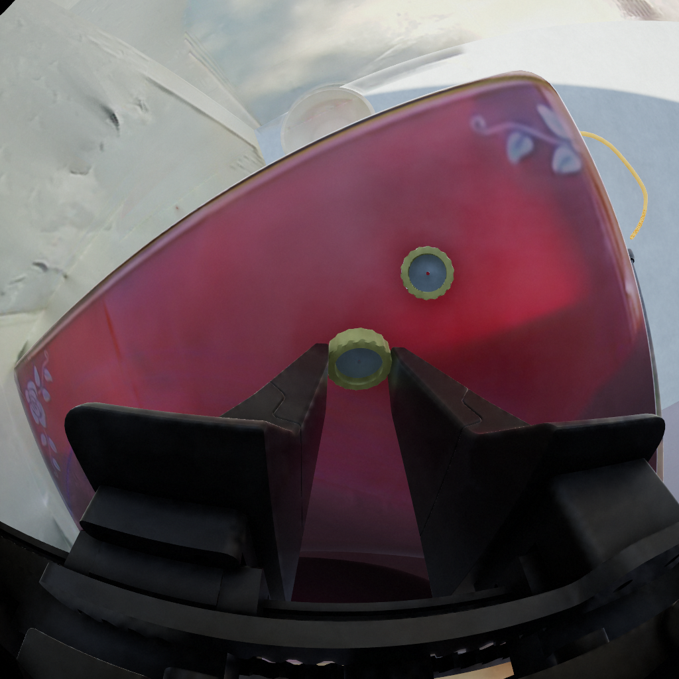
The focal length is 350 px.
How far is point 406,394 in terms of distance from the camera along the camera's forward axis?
90 millimetres

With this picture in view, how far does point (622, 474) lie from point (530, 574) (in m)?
0.021

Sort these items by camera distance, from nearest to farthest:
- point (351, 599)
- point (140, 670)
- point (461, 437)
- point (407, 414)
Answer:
point (140, 670) → point (461, 437) → point (407, 414) → point (351, 599)

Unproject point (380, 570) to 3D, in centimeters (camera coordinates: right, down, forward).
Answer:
(2.3, 12.9, 16.5)

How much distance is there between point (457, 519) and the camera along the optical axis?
0.193ft

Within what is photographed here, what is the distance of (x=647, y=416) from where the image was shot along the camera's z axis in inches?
1.49

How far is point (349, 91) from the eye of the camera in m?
0.950

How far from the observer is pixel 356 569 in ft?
0.519

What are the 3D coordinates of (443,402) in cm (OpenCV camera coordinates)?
(2.2, 1.3, 7.0)

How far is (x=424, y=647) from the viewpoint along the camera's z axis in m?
0.025

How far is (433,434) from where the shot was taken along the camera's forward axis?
0.237ft

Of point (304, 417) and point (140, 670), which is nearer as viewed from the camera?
point (140, 670)

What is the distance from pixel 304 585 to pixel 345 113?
4.210 feet

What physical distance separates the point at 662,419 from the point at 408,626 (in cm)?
4.8

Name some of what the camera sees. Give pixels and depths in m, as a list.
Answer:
- yellow ring cap (355, 338): 0.102 m

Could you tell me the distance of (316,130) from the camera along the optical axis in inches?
43.07

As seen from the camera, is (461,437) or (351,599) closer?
(461,437)

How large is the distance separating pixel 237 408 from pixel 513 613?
5.5cm
